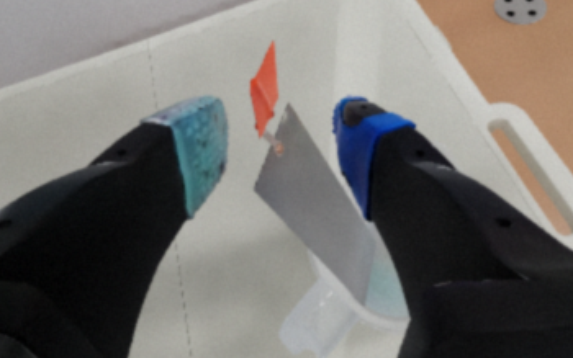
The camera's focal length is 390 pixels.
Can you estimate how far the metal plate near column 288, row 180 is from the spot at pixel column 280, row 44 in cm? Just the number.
23.9
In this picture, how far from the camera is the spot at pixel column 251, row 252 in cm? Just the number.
29.6
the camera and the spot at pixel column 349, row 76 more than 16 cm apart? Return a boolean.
true
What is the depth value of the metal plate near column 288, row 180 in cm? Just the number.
16.9
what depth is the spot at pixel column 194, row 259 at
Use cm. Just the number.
30.4
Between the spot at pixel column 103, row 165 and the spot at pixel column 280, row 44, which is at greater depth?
spot at pixel column 280, row 44
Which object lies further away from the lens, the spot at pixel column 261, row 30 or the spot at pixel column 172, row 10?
spot at pixel column 172, row 10
